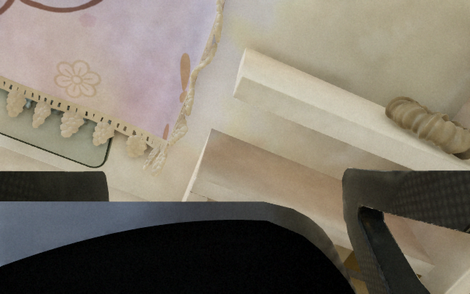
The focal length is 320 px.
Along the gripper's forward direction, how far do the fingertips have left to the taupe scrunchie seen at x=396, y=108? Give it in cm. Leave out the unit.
15.7
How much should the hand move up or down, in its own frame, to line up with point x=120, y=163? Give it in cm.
down 8.7
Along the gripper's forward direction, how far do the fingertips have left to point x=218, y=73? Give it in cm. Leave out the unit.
23.1
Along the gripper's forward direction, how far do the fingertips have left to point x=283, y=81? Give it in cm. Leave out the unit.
14.1
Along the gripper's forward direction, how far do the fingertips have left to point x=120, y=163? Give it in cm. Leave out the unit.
25.1
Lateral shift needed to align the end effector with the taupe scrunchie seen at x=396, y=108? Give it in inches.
right 5.2
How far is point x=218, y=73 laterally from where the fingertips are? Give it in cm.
left 1.3
